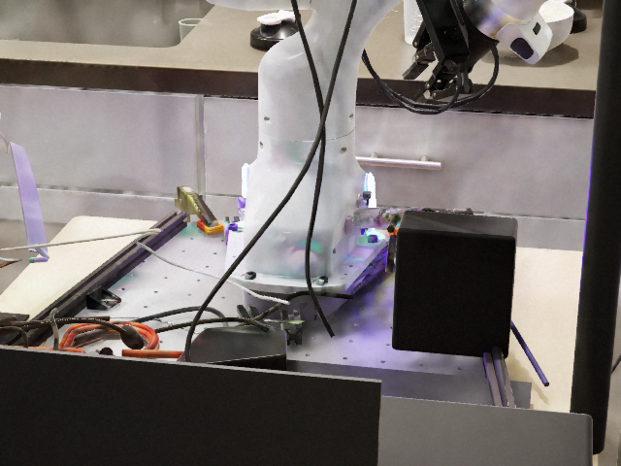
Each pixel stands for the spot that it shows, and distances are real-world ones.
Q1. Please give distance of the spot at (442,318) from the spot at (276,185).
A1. Approx. 0.8 ft

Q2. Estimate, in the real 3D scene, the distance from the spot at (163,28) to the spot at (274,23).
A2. Approx. 1.6 ft

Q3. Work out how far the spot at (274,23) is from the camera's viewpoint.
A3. Approx. 7.0 ft

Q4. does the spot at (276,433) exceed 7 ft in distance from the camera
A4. No

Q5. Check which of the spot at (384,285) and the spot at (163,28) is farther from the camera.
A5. The spot at (163,28)

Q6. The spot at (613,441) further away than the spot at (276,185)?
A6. Yes

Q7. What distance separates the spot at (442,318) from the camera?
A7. Approx. 4.7 ft

